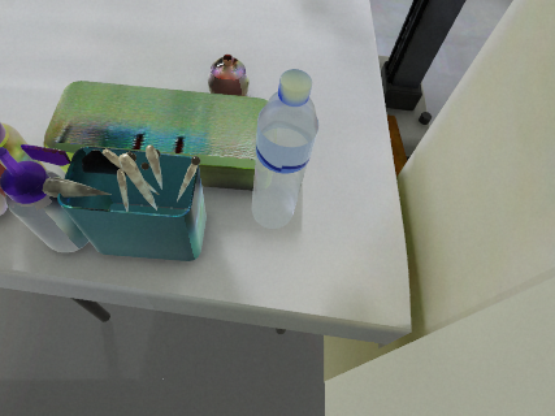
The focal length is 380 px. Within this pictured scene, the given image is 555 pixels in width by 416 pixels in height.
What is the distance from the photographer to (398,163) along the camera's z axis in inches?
37.75

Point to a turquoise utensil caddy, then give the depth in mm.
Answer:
(130, 228), 425 mm

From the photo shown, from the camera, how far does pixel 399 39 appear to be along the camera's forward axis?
1280mm

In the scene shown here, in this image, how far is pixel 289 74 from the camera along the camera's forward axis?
0.349 meters

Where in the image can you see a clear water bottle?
[287,154]

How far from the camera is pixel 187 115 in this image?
52.6 centimetres

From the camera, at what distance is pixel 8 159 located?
0.363 m

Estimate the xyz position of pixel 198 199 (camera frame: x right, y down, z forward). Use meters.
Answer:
(-0.092, -0.010, 0.448)

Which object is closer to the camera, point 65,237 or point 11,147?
point 11,147

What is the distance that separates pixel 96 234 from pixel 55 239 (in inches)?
2.26

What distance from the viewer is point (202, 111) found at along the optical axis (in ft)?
1.745

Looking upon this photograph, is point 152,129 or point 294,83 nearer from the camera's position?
point 294,83

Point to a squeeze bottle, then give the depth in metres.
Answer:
(22, 193), 0.385 metres

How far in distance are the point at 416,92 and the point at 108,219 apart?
1.224m

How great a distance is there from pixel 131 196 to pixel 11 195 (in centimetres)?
15.1

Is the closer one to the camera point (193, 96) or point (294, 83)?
point (294, 83)

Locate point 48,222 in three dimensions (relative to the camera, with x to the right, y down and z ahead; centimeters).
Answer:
(-25.2, 1.6, 42.5)

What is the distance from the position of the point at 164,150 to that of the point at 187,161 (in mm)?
74

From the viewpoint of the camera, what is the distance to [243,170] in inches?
20.21

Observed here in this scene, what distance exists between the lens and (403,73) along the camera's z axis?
130.4cm
